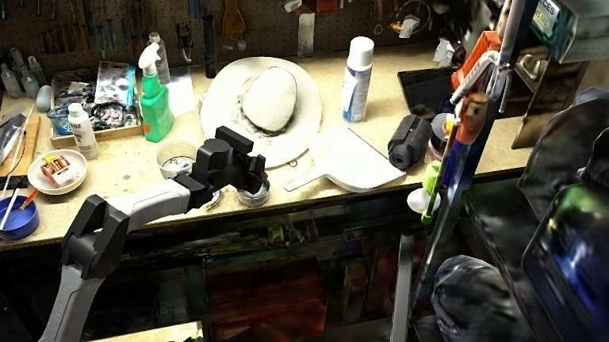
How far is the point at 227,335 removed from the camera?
1848 millimetres

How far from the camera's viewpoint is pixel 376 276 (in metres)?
1.936

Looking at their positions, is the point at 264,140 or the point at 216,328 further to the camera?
the point at 216,328

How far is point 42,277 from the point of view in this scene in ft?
4.920

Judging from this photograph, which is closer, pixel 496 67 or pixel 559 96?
pixel 496 67

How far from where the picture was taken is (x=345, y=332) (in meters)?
2.254

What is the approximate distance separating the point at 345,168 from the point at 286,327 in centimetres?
65.0

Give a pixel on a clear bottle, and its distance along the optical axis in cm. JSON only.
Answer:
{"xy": [36, 72], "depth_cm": 168.9}

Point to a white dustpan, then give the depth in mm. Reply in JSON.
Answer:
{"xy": [358, 175], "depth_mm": 1561}

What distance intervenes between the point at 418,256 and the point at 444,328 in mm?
490

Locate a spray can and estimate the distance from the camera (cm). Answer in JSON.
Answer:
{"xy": [354, 93], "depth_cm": 161.7}

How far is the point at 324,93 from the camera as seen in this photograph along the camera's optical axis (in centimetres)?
179.2

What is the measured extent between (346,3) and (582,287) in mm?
1210

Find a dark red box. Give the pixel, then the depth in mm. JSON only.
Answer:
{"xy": [278, 287], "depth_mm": 1854}

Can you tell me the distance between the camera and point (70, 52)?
68.08 inches

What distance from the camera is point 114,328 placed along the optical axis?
173.5cm

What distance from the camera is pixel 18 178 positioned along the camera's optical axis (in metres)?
1.485

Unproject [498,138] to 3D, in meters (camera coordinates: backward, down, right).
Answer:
(-1.685, -0.096, 0.563)

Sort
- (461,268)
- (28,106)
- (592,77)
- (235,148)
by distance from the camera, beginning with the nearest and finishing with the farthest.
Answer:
1. (235,148)
2. (461,268)
3. (592,77)
4. (28,106)

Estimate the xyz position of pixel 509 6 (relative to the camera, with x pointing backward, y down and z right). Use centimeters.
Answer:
(-86.8, -24.6, 30.7)

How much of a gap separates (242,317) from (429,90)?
910 mm
